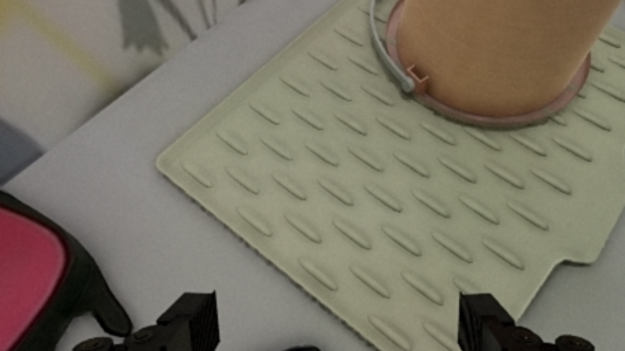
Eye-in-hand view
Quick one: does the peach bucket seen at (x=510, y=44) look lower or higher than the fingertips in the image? Higher
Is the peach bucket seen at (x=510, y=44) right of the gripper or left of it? Right
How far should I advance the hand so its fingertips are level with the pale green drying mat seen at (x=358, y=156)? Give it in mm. 218 millimetres
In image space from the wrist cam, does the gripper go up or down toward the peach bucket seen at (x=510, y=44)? Up
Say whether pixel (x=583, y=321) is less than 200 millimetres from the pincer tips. No
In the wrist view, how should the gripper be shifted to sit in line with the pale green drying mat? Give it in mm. 12 millimetres right, 27 millimetres up
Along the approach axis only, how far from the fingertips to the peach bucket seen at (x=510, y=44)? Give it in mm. 184 millimetres
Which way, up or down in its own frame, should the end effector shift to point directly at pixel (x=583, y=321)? Down
